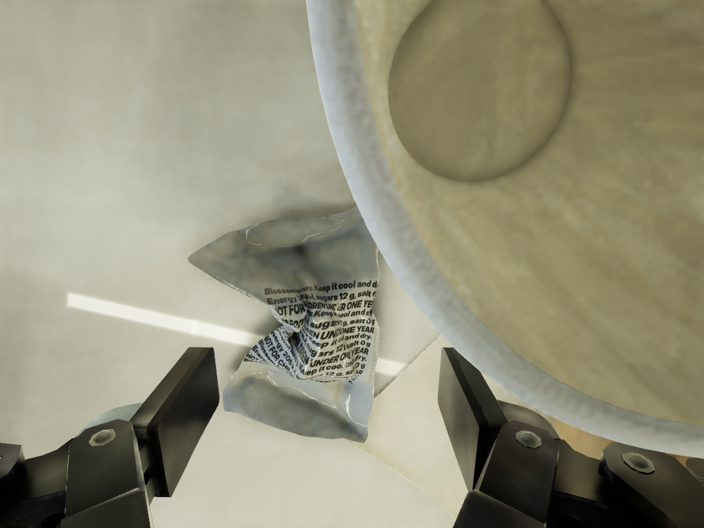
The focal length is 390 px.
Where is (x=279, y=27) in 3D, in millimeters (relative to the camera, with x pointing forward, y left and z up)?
(126, 24, 77)

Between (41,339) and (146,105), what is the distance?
109 millimetres

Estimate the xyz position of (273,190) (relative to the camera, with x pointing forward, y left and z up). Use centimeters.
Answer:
(14.4, 2.9, 2.7)

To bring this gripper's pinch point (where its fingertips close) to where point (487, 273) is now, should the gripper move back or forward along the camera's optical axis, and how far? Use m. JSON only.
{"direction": "back", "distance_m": 0.077}

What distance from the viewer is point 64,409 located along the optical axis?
0.176m

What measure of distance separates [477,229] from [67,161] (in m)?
0.144

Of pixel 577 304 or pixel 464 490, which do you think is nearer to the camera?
pixel 577 304

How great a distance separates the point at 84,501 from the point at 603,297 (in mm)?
93

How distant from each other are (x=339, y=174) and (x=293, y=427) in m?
0.104

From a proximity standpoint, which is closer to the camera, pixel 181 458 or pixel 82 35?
pixel 181 458

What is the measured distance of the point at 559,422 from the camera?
16.6 cm

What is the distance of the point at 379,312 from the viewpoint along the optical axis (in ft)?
0.525

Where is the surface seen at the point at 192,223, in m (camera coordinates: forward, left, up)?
(0.148, 0.060, 0.015)

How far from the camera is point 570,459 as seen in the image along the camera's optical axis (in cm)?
8.2

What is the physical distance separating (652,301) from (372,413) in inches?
5.26

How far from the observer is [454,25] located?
120mm

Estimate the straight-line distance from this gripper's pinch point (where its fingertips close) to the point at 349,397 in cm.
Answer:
4.5

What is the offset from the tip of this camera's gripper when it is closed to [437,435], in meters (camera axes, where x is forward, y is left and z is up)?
(0.045, -0.047, -0.046)

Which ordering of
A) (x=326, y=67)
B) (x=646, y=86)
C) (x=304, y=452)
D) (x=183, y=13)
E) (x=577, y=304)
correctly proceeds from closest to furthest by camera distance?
(x=326, y=67)
(x=577, y=304)
(x=646, y=86)
(x=183, y=13)
(x=304, y=452)

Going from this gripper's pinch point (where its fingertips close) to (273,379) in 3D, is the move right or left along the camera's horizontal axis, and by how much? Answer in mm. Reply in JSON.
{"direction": "left", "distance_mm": 26}

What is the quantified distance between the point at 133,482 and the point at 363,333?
9.0 cm

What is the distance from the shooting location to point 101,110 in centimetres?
13.5

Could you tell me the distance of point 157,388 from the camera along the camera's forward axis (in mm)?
100

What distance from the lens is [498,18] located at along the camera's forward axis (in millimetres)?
119

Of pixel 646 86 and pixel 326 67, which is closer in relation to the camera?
pixel 326 67

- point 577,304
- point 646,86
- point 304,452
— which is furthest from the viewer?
point 304,452

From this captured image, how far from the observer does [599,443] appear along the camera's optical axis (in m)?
0.136
